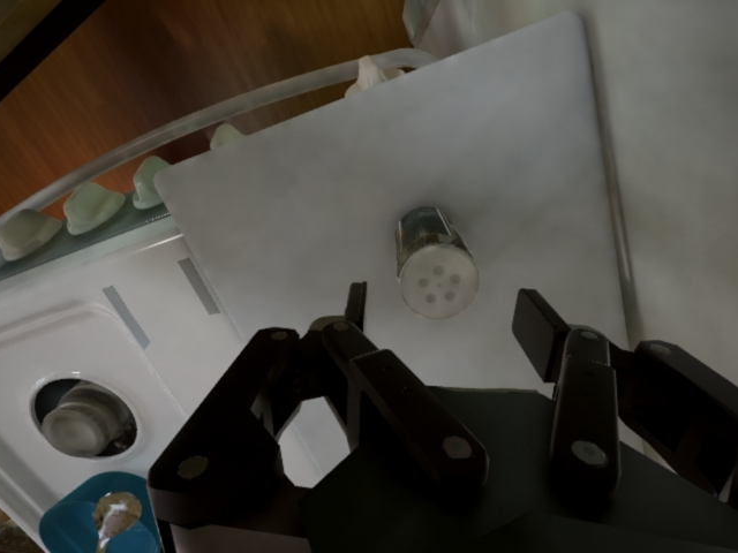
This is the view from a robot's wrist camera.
Question: Is the white panel @ (419, 8) farther from the camera than the oven door handle @ (281, 89), or is it the other way around?
Answer: the white panel

Question: Compute the depth of the stove knob @ (99, 207) in camera coordinates. [millimeters]
Answer: around 337 millimeters

Question: Between the metal spoon @ (122, 514) and the oven door handle @ (281, 89), how far is it? [millimeters]
Answer: around 439 millimeters

Question: How far does the camera sit from the spot at pixel (100, 543)? [millimeters]
Answer: around 376 millimeters

Question: I want to know how far the spot at pixel (191, 482) is from the camera. [millimeters]
Answer: around 69 millimeters

Question: Could you tell me how far apart the white panel @ (419, 8) and the stove knob @ (99, 207) really are? [millimeters]
Answer: around 621 millimeters

Question: Which of the spot at pixel (249, 512) and the metal spoon @ (122, 514) is at the front, depth-wise?
Answer: the spot at pixel (249, 512)

Question: Distance of the spot at pixel (343, 252) from the lens? [millimeters]
Answer: around 277 millimeters

